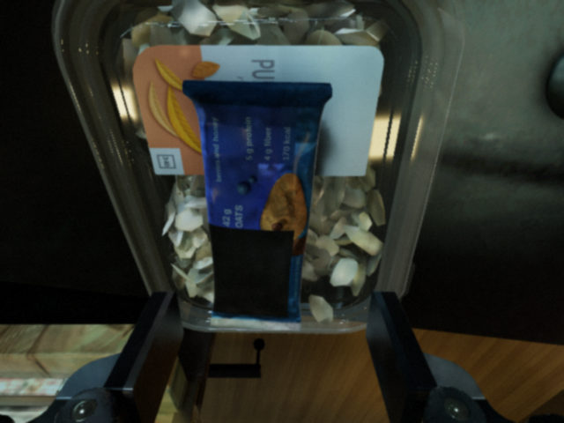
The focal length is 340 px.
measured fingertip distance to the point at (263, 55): 3.4 inches
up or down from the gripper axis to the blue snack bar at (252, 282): down
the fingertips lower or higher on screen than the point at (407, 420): higher
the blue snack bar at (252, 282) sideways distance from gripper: left: 0.5 inches
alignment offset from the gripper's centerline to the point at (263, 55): left: 0.1 inches, up: 3.2 inches
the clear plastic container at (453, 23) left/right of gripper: right
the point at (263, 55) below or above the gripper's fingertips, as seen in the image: above
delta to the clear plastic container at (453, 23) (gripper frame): right: 2.3 inches, up: 3.6 inches, forward: 1.0 inches
